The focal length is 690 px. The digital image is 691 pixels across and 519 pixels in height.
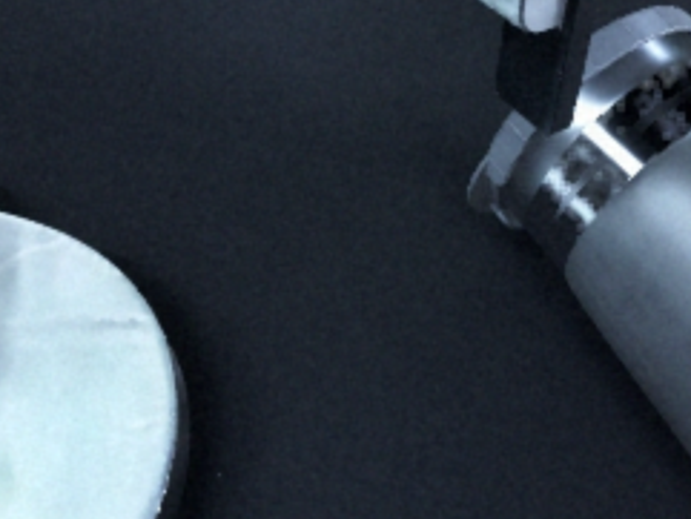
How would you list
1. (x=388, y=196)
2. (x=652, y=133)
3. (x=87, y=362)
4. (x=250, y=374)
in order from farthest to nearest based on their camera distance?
(x=388, y=196) → (x=250, y=374) → (x=87, y=362) → (x=652, y=133)

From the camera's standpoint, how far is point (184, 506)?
199 mm

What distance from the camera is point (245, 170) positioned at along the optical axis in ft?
0.856

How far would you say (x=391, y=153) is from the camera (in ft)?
0.881

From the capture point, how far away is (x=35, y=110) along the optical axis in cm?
27.1

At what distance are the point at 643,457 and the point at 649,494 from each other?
0.038 feet

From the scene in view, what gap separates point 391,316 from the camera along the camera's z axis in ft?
0.760

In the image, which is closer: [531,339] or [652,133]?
[652,133]

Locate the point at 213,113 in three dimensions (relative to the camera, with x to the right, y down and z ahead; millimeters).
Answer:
(-49, -56, 275)

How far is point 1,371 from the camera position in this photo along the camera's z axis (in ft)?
0.647

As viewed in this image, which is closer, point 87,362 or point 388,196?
point 87,362

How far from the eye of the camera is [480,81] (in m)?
0.292

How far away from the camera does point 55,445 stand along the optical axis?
0.187 m

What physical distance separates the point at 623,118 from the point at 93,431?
0.162m

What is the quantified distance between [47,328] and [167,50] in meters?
0.136

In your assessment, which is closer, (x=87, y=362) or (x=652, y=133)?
(x=652, y=133)

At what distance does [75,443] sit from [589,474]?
14.5 cm

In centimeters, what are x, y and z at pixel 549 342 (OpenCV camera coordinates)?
(7.0, 2.8, 22.8)

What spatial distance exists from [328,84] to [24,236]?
0.418ft

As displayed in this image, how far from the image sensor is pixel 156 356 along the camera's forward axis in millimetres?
200

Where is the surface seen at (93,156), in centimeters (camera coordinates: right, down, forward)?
(-8.8, -3.7, 26.1)

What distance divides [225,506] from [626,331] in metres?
0.122

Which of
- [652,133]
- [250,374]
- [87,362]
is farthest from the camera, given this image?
[250,374]
